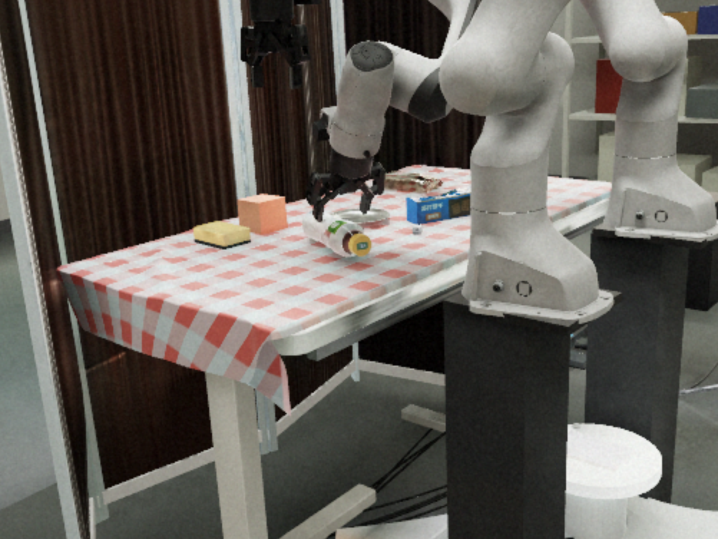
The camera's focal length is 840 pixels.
How far is the white bottle near (331, 234) from where the picture was taken? No need to be exact.
Looks like 1.5 m.
Pick the nearer of the blue cracker box near (440, 208) and the shiny snack bag near (426, 182).
The blue cracker box sits closer.
Give the range difference of the yellow sponge near (237, 235) relative to the spot at pixel (265, 340). No need to be exact.
The yellow sponge near (237, 235) sits 0.4 m further back.
camera to the spot at pixel (191, 267) distance pls
No need to be exact.
Around 1.5 m.
Which is the far one, the spot at pixel (416, 446) or the spot at pixel (394, 255)?
That would be the spot at pixel (416, 446).
